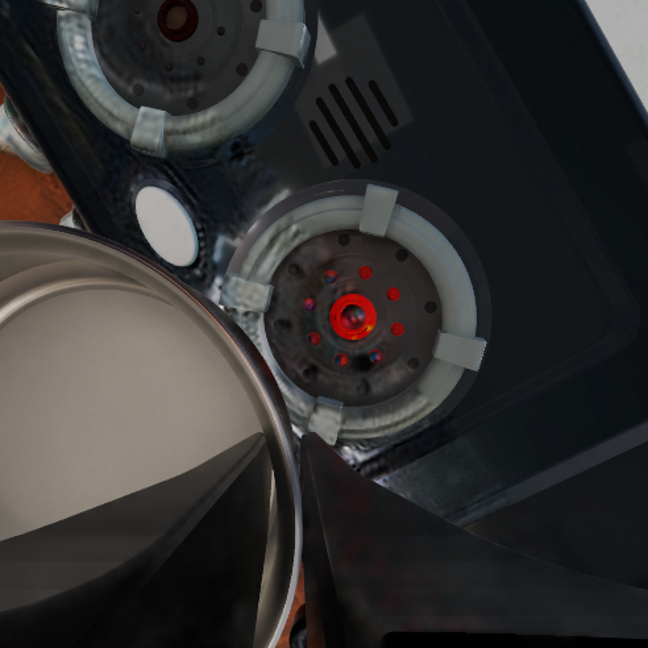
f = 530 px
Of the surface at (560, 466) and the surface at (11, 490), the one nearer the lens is the surface at (11, 490).
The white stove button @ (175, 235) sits 18.1 centimeters from the camera.
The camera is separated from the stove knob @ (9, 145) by 19.9 centimeters.
